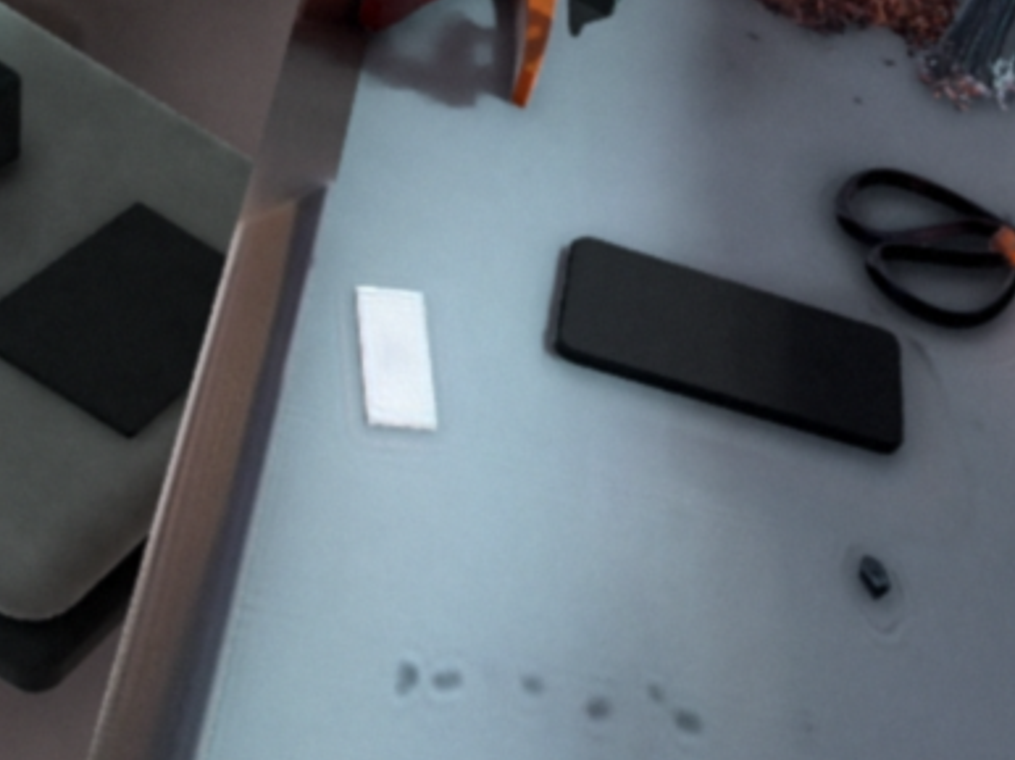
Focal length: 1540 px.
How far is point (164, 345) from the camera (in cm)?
116.9
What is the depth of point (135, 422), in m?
1.12
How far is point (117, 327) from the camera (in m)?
1.16
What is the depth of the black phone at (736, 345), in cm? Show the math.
Physical size ≈ 15.2 cm
Opposite edges: (560, 293), (904, 396)
Size in pixels = √((904 - 560)² + (396 - 293)²) = 359 px
Distance = focal length × physical size / size in pixels = 1540 × 15.2 / 359 = 65.2 cm
